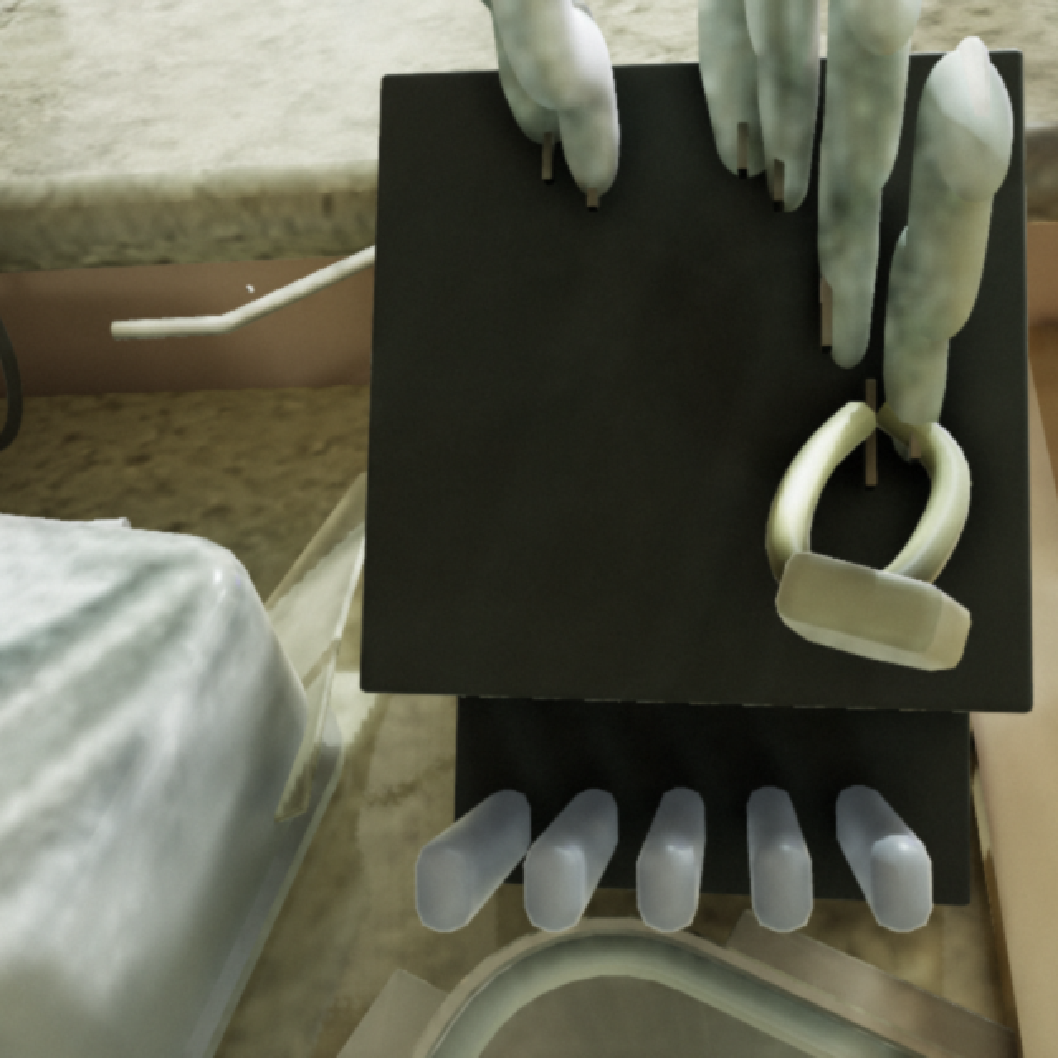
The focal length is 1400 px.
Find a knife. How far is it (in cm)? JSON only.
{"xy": [956, 159], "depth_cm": 17.3}
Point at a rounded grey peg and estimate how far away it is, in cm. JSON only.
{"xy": [663, 853], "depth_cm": 25.7}
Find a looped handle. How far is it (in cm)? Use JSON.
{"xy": [832, 589], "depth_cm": 17.6}
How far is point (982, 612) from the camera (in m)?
0.259
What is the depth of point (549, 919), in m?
0.259
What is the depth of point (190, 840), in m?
0.356
